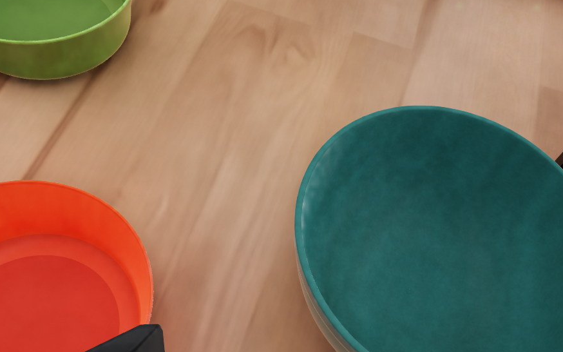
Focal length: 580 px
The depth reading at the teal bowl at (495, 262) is 0.315 m.
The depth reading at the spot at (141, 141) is 0.348 m.
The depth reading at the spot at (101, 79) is 0.370 m.
